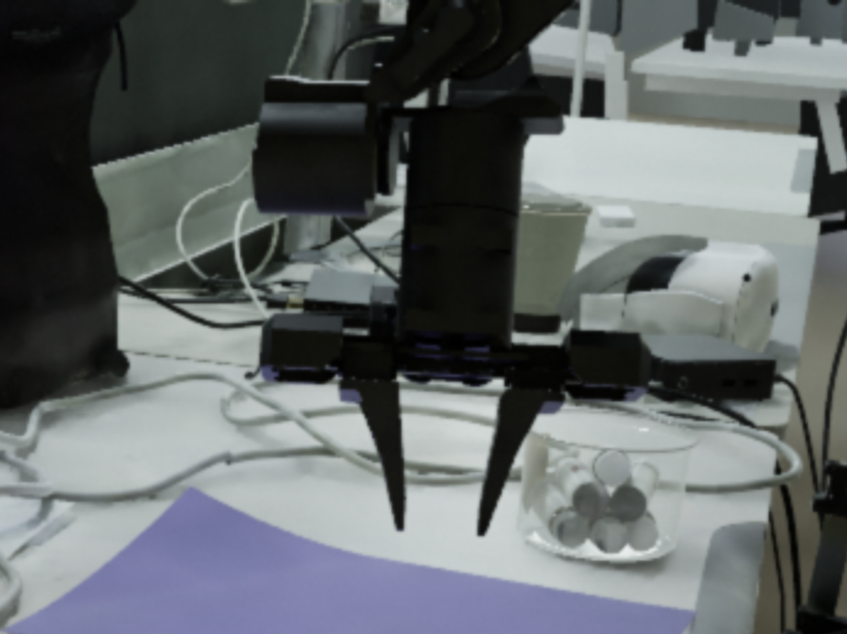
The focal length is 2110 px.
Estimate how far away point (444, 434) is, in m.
1.65
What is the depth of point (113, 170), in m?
2.39
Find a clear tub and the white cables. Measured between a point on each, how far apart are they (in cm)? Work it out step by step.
Clear tub: at (554, 451), depth ≈ 132.4 cm
White cables: at (297, 417), depth ≈ 152.9 cm
Offset in the image plane ≈ 15.5 cm
Depth offset = 152.9 - 132.4 = 20.5 cm
Distance = √(offset in the image plane² + depth offset²) = √(15.5² + 20.5²) = 25.7 cm
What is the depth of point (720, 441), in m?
1.68
